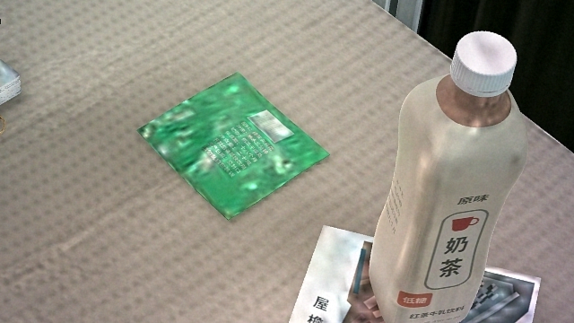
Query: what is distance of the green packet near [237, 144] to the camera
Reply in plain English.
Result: 944 mm or so.
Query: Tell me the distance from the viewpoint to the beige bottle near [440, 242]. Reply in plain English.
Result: Depth: 789 mm.
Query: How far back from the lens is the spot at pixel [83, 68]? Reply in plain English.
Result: Around 991 mm.
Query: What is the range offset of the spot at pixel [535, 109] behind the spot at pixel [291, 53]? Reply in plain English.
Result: Estimated 385 mm.
